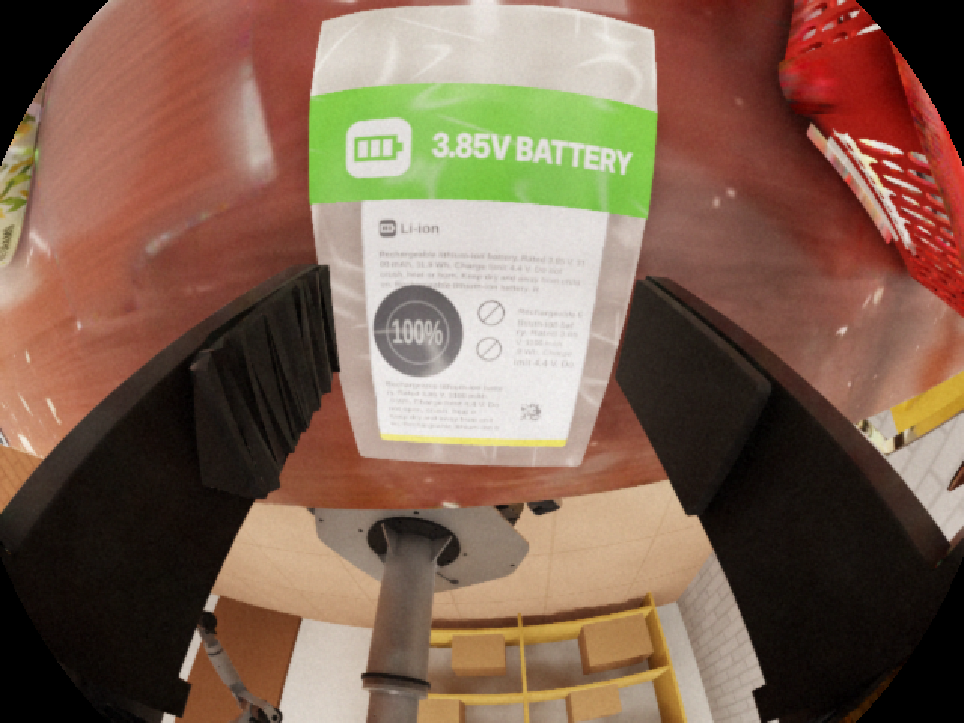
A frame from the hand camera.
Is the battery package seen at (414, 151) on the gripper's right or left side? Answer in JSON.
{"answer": "left"}
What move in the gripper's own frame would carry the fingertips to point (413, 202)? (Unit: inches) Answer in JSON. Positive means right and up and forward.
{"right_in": -1, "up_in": 1, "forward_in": 1}
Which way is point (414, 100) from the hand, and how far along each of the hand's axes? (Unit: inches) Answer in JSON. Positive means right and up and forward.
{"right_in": -1, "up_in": 2, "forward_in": 1}
